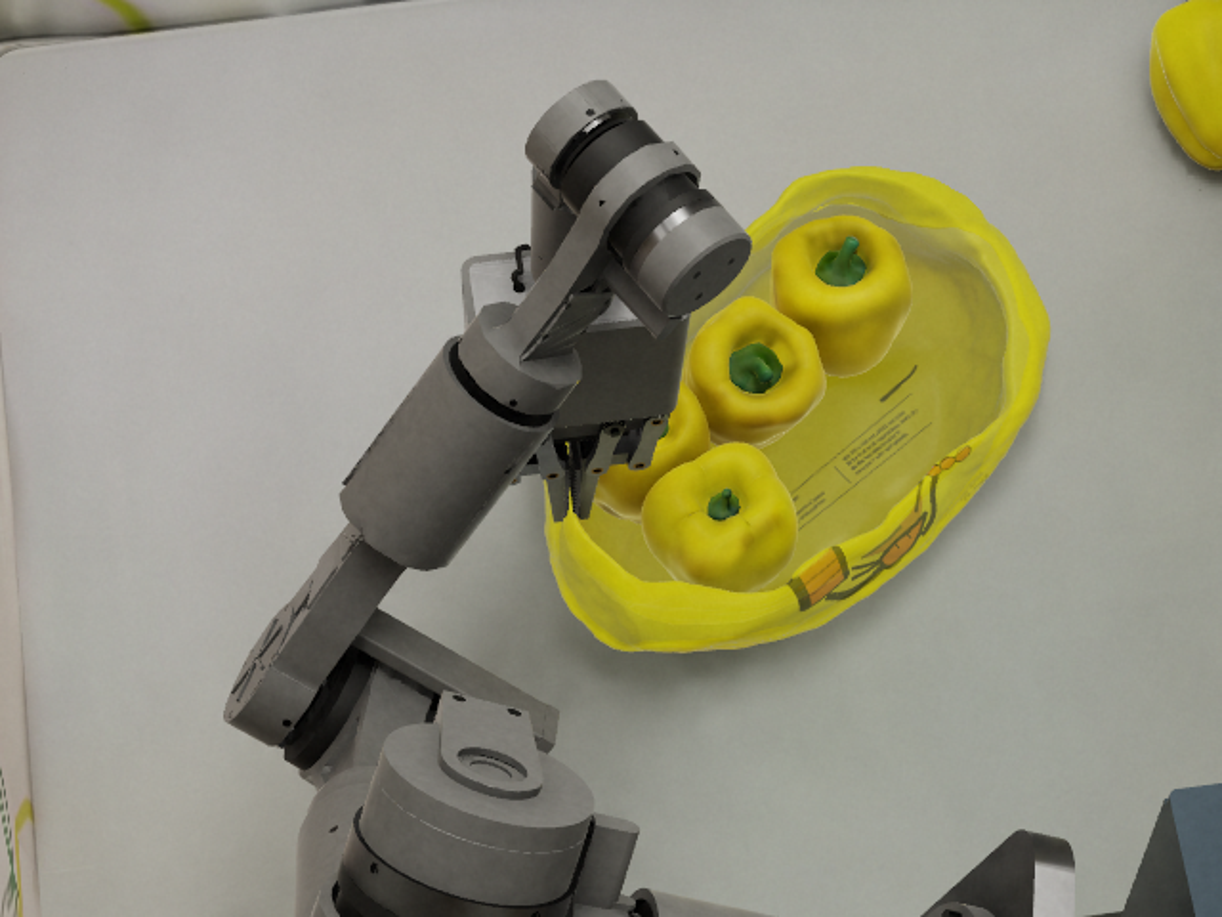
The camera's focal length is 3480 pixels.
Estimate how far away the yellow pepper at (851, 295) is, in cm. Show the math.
Physical span ≈ 7.9 cm
Edge pixels: (797, 227), (891, 345)
Span in the image = √((891 − 797)² + (345 − 227)²) = 151 px
Distance = focal length × physical span / span in the image = 3480 × 7.9 / 151 = 182.1 cm
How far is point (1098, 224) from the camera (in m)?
1.884
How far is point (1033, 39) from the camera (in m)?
1.937
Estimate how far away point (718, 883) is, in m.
1.723
